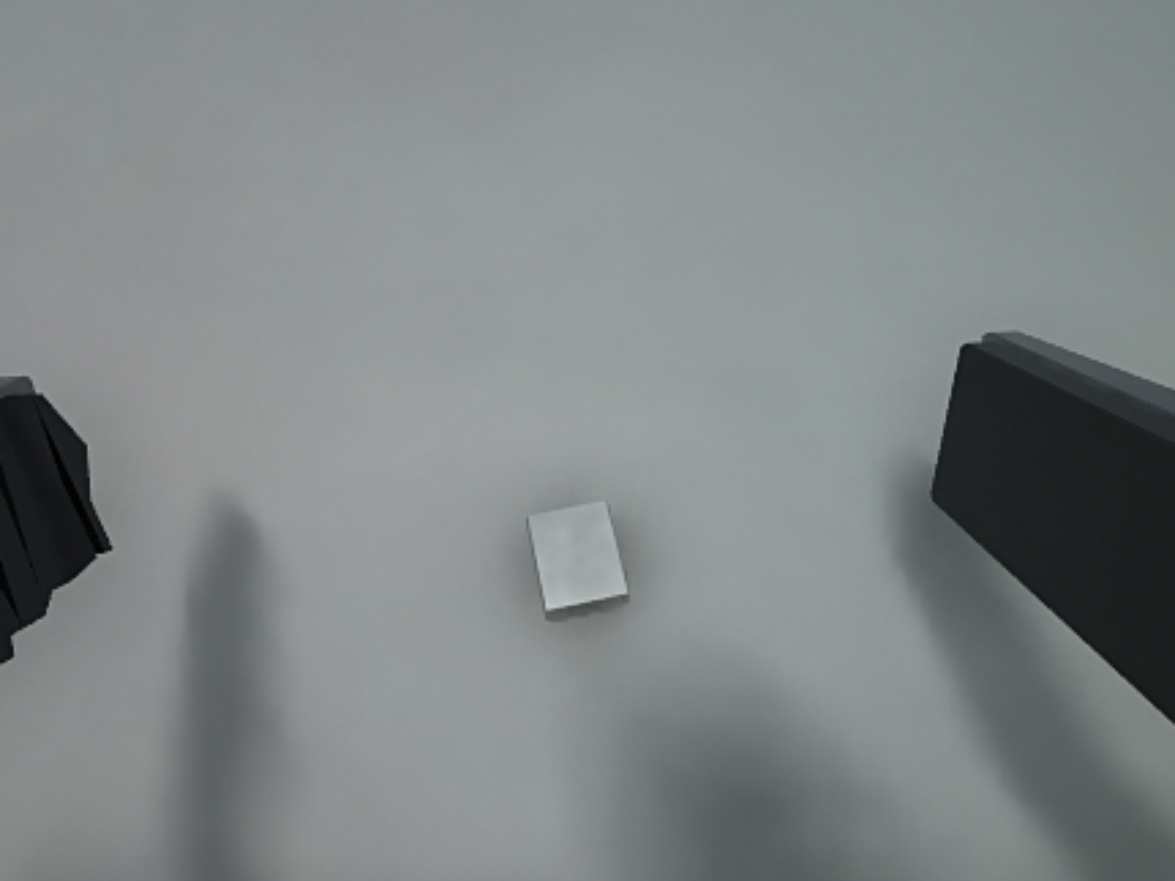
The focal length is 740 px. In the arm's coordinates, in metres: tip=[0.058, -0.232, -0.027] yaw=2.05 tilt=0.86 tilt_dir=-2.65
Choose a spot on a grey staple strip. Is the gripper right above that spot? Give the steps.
Grey staple strip: at (590, 571)
Going straight down, the gripper lands at: (532, 522)
Gap right in the image ~ 0.007 m
Gap up in the image ~ -0.007 m
Image right, in the arm's axes = (cos(yaw), sin(yaw)) = (cos(2.05), sin(2.05)) = (-0.461, 0.887)
Image up, in the arm's axes = (-sin(yaw), cos(yaw)) = (-0.887, -0.461)
Move = gap right * image right + gap up * image up = 0.007 * (-0.461, 0.887) + (-0.007) * (-0.887, -0.461) = (0.003, 0.009) m
Target = tip + move = (0.058, -0.232) + (0.003, 0.009) = (0.061, -0.223) m
Length of the move = sqrt(0.003**2 + 0.009**2) = 0.009 m
Lined up (within 0.02 m)? 0.009 < 0.02, so yes
